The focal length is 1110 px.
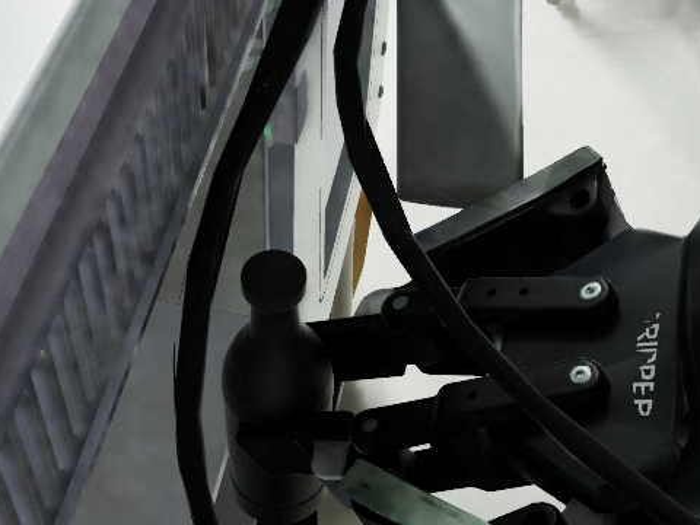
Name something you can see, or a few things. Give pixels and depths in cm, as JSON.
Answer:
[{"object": "black bottle", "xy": [269, 384], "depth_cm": 29.6}]

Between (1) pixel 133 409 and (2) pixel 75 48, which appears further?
(1) pixel 133 409

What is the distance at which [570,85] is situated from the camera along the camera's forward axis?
1.50 m

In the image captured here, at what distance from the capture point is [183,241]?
410mm

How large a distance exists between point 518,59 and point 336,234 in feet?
0.41

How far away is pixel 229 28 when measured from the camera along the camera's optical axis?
0.22m

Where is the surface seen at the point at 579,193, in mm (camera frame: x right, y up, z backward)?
(63, 19, -306)

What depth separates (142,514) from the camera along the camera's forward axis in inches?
15.02

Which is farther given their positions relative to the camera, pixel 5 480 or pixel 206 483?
pixel 206 483

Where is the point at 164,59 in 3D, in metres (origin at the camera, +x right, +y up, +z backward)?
(-0.030, 0.032, -0.176)

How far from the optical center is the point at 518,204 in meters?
0.31

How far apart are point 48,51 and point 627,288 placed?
0.607ft

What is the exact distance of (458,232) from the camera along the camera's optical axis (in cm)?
31.2

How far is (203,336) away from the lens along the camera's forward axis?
218mm

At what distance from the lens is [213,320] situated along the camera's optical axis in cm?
43.6

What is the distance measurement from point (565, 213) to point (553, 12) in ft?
4.50

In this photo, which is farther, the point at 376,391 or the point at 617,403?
the point at 376,391

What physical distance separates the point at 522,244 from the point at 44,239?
0.634ft
